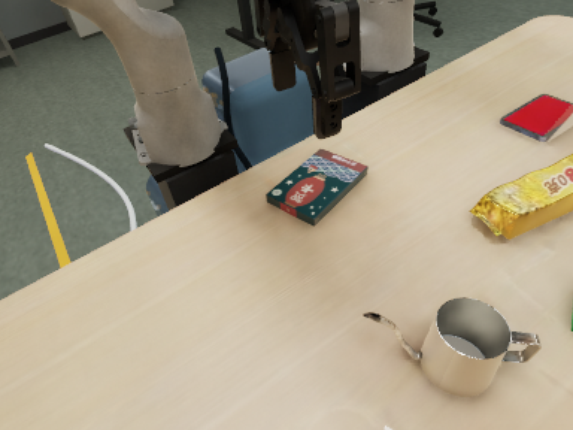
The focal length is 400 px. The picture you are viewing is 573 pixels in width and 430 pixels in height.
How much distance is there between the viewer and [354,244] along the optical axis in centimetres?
57.3

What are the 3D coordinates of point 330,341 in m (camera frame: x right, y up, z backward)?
(0.051, -0.148, -0.473)

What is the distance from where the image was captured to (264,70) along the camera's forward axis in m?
0.91

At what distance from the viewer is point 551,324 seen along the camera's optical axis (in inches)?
18.44

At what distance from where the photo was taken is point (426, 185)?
2.110ft

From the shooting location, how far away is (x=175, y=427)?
416 mm

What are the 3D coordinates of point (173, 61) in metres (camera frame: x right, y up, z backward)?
(-0.176, 0.239, -0.612)

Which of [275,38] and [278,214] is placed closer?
[275,38]

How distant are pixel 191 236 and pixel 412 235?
325 millimetres

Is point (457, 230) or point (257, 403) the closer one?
point (257, 403)

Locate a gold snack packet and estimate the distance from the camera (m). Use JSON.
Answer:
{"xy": [497, 206], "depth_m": 0.541}

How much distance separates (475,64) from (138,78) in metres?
0.71

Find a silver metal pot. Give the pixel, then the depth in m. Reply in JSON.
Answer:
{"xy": [476, 344], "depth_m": 0.454}

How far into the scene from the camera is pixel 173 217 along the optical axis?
64.4 cm

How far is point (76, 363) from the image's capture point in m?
0.47

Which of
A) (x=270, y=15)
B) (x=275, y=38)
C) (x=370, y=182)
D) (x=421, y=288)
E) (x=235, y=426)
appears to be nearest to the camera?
(x=270, y=15)

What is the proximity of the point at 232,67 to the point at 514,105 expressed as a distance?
594 mm

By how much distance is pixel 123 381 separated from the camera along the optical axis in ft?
1.49

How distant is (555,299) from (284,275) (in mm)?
321
